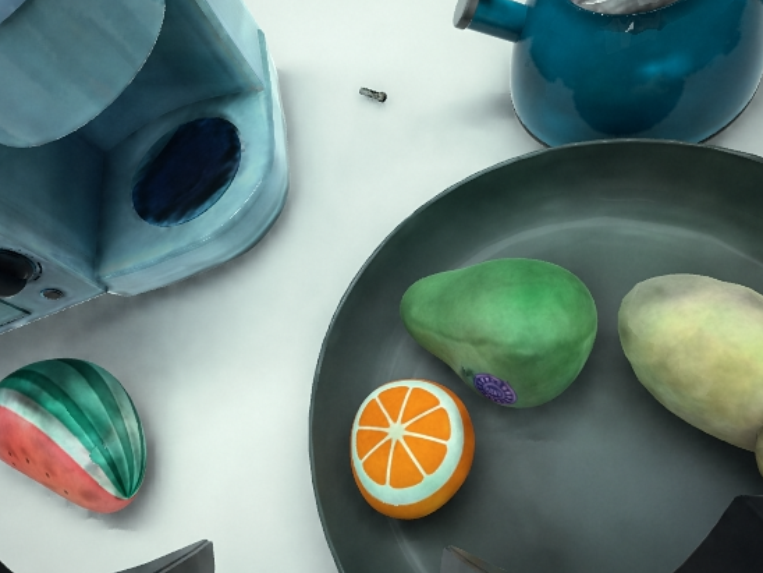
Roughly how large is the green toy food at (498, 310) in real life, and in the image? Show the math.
Actual span ≈ 6.7 cm
Opposite edges: (451, 270), (576, 377)
Span in pixels = sqrt((576 - 451)^2 + (377 - 270)^2) = 165 px
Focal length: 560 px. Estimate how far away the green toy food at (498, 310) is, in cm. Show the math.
Distance = focal length * actual span / span in pixels = 560 * 6.7 / 165 = 22.7 cm
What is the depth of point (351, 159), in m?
0.365
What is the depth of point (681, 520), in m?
0.217
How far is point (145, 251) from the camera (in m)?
0.340
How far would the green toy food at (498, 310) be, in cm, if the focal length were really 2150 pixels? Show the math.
Distance = focal length * actual span / span in pixels = 2150 * 6.7 / 165 = 87.3 cm
